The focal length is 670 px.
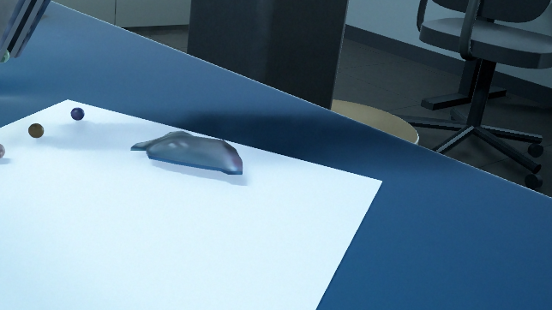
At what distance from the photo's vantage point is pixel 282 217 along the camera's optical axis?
0.319m

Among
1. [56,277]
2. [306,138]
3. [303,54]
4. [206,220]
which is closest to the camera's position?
[56,277]

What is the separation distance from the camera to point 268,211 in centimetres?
32.2

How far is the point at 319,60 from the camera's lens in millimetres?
894

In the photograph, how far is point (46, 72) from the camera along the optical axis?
0.484m

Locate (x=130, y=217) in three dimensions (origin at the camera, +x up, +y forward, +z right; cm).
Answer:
(-2.8, 30.0, -6.5)

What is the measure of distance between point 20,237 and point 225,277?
8.6 cm

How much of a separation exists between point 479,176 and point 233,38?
503 mm

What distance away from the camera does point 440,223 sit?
0.337 metres

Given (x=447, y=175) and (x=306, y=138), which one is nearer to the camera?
(x=447, y=175)

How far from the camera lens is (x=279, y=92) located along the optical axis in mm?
511

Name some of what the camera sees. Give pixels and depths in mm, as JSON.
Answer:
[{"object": "curved grey fragment", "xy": [183, 154], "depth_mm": 348}]

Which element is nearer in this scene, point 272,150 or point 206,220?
point 206,220

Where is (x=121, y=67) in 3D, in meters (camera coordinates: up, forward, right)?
(0.068, 0.521, -0.120)

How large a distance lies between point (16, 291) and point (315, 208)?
0.147 metres

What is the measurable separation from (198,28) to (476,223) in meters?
0.626

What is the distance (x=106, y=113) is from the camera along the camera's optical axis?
0.419 meters

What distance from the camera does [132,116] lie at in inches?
16.69
